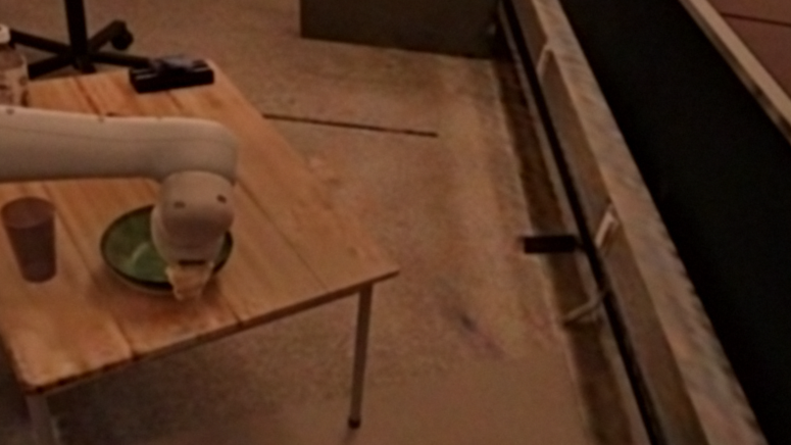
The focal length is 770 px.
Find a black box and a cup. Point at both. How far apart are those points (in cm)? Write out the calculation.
Black box: pixel (145, 76), depth ≈ 159.0 cm
Cup: pixel (35, 214), depth ≈ 112.9 cm
Gap across the image ≈ 32.4 cm
Depth gap = 159.0 - 112.9 = 46.1 cm
Total distance = sqrt(gap across the image^2 + depth gap^2) = sqrt(32.4^2 + 46.1^2) = 56.3 cm
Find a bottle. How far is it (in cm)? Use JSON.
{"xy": [13, 78], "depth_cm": 129.0}
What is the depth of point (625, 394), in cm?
177.3
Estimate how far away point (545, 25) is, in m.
2.311
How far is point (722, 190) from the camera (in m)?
1.479
